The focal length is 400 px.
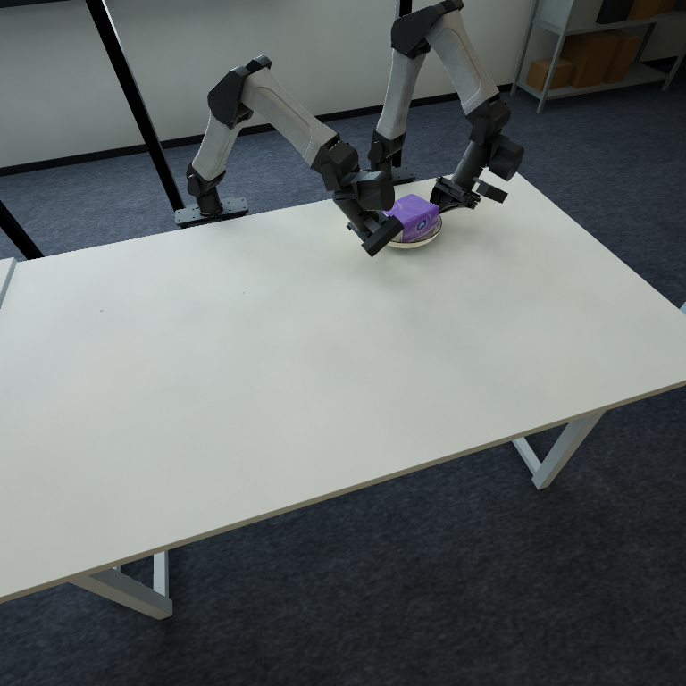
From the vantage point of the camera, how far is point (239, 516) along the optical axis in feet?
1.948

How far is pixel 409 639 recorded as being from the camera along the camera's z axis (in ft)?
3.628

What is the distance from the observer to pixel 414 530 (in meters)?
1.284

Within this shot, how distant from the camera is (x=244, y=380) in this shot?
749mm

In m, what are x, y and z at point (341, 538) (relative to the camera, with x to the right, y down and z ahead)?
(-0.004, 0.629, 1.278)

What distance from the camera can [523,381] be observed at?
72.0cm

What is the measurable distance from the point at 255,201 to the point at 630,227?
2.226m

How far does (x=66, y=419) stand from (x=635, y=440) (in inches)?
68.29

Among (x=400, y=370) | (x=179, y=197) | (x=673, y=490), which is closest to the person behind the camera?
(x=400, y=370)

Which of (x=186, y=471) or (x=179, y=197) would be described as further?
(x=179, y=197)

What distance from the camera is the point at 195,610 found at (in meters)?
1.172

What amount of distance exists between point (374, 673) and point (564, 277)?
112.5cm

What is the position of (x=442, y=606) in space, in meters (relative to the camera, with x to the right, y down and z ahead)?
(0.289, 0.764, 1.152)

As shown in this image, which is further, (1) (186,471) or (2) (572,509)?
(2) (572,509)

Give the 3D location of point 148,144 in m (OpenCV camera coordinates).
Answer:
(-0.797, -0.815, 1.627)

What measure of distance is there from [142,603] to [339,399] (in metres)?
0.829

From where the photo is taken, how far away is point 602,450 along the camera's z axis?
142.3 cm

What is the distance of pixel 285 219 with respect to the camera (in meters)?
1.080

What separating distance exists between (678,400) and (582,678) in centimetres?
106.0

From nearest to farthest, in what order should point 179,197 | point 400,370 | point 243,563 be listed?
point 400,370
point 243,563
point 179,197

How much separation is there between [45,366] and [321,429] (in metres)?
0.578

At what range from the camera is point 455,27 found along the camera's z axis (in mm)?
792
